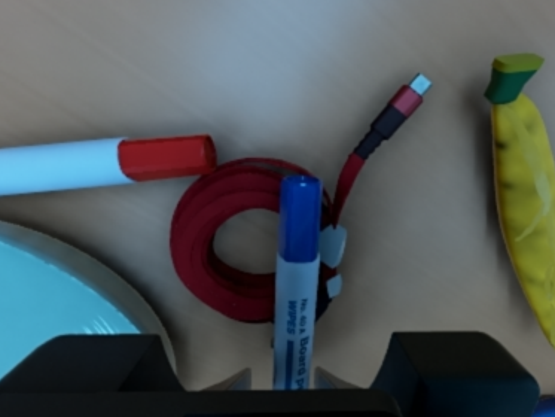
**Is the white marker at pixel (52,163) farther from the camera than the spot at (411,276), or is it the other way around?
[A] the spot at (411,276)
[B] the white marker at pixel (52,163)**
[A]

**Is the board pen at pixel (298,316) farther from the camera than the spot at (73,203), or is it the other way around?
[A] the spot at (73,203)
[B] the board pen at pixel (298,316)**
[A]

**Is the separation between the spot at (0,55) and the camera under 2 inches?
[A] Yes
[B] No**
[B]

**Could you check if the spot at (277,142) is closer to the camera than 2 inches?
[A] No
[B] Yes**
[A]

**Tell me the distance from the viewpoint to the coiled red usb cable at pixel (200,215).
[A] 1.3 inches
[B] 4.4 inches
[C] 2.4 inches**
[B]

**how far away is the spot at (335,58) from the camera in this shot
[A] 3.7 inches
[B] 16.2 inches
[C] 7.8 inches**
[A]

